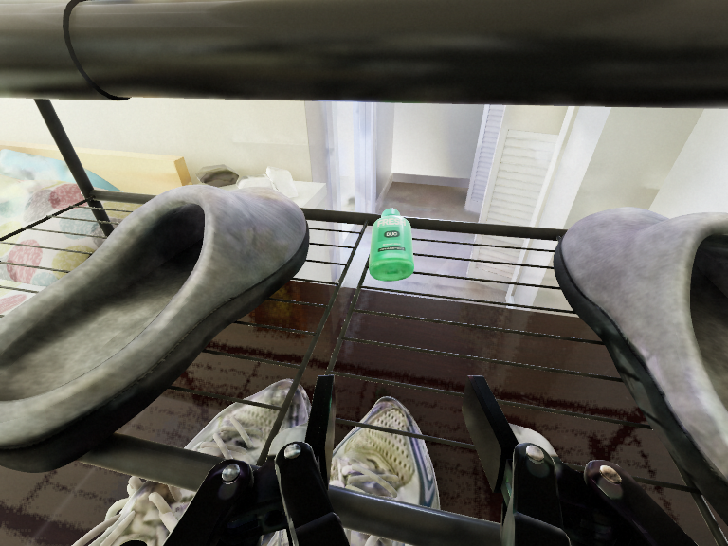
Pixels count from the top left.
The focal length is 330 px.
depth to the spot at x=175, y=232 ... 26.6 cm
depth to the spot at x=112, y=446 ... 16.4 cm
depth to the spot at x=490, y=61 ... 4.0 cm
depth to the spot at x=107, y=426 ... 16.0 cm
depth to the spot at x=699, y=326 ... 20.7 cm
